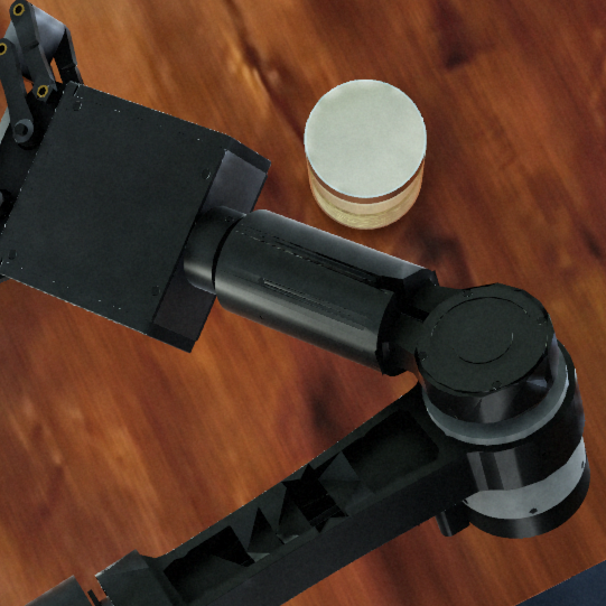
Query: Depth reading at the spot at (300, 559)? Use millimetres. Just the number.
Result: 833
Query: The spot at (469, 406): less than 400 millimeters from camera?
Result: no
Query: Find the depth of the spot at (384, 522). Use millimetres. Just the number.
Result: 843
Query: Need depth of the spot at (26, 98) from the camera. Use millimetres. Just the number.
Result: 956
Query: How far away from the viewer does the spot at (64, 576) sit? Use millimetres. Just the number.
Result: 1388
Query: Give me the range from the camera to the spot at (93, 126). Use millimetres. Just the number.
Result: 929
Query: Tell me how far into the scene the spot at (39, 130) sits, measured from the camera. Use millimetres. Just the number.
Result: 950
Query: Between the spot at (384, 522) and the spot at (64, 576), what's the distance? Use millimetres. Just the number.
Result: 584
